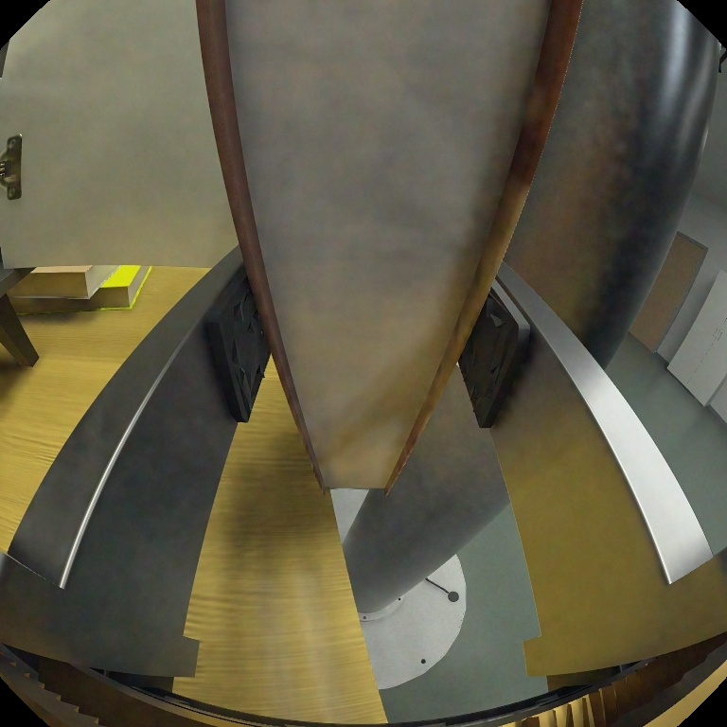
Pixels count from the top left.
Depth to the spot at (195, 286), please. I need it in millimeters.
48 mm
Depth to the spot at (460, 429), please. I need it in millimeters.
251 mm
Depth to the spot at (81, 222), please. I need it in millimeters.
201 mm
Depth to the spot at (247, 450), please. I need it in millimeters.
285 mm
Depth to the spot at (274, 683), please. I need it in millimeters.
133 mm
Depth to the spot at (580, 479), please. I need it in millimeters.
29 mm
